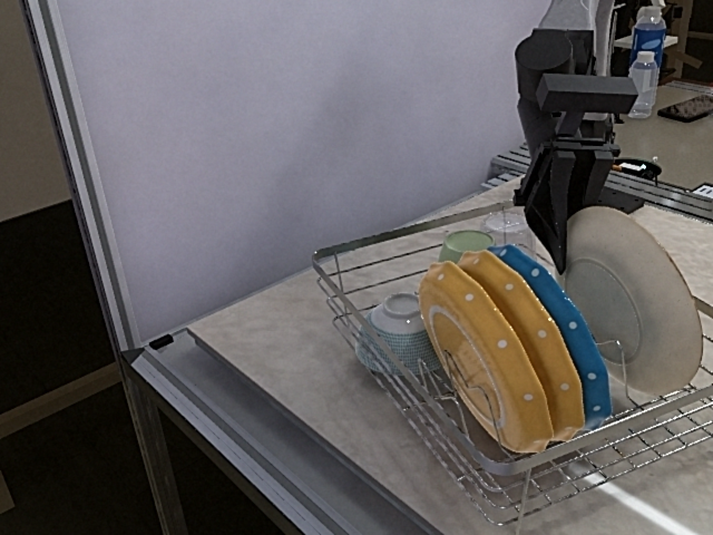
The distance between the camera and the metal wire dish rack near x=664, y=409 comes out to 61.0 cm.
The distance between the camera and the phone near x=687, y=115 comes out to 149.9 cm.
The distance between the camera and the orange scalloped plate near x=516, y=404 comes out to 61.0 cm.
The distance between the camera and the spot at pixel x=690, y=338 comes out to 65.6 cm.
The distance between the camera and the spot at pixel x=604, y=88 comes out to 71.8 cm.
